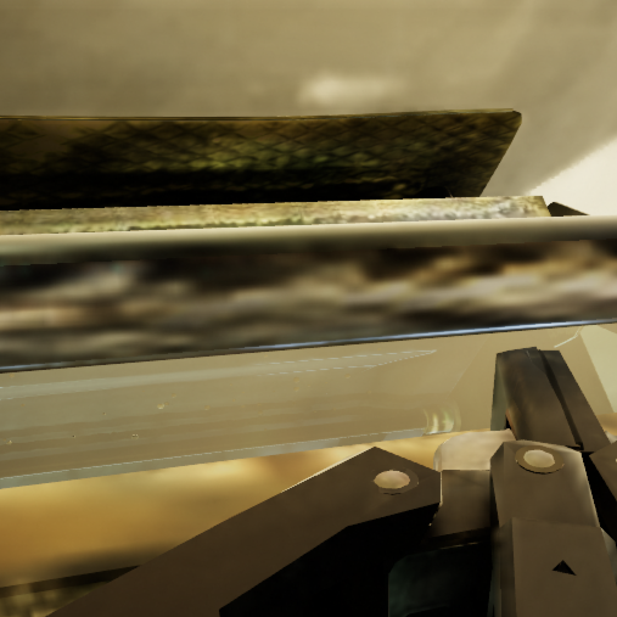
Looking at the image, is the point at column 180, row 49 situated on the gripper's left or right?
Pretty sure it's left.
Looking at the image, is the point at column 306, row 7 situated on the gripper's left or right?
Pretty sure it's left.
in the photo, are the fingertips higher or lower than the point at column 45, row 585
In the photo, the fingertips appear higher than the point at column 45, row 585.
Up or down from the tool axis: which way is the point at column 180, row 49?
Move up.
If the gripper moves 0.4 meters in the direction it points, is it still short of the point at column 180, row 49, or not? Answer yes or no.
No.
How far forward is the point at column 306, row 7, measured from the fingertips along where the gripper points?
Around 0.185 meters to go.
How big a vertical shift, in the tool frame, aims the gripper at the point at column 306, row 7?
That's 0.050 meters up, gripper frame.
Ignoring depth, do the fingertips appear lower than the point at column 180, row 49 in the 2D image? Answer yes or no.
Yes.
